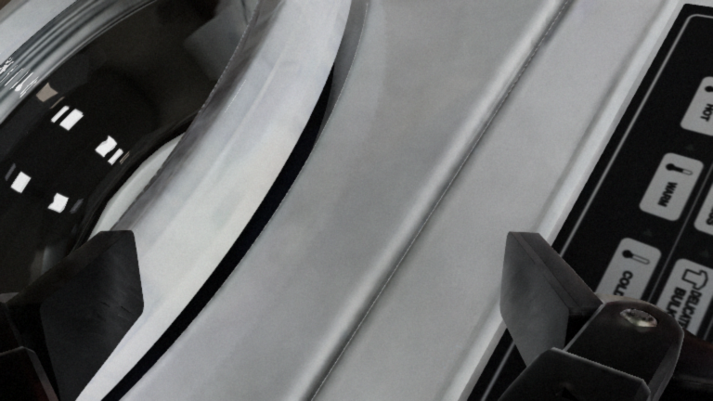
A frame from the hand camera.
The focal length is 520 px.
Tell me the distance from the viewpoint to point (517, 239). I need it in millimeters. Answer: 113 mm.
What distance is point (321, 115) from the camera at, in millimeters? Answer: 293 mm.
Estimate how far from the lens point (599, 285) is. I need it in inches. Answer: 6.1 in.
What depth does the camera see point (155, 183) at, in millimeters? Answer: 211 mm.
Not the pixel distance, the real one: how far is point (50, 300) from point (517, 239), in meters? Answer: 0.091 m.
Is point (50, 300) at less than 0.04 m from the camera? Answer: No.
